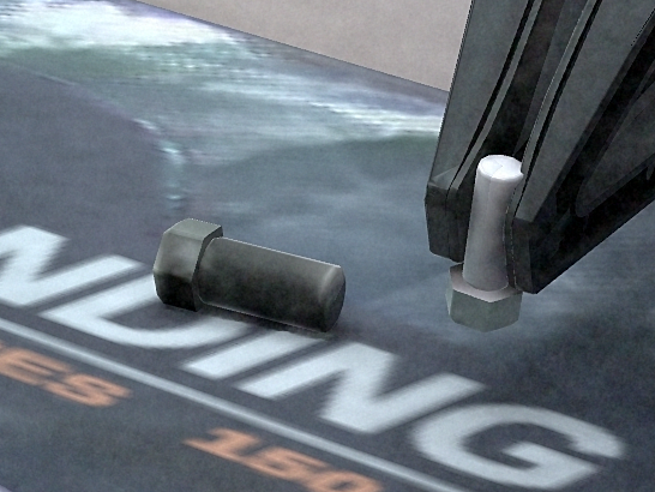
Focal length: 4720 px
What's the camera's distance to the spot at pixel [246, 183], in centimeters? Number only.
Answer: 66.6
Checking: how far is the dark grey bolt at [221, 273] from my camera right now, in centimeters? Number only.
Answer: 61.1
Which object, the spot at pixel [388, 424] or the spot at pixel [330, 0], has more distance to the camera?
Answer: spot at pixel [330, 0]
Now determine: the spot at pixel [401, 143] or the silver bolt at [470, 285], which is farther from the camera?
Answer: spot at pixel [401, 143]
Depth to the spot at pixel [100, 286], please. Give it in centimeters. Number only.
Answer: 62.2
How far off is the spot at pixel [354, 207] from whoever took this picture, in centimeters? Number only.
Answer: 65.9
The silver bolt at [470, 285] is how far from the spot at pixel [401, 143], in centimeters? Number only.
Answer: 11.0
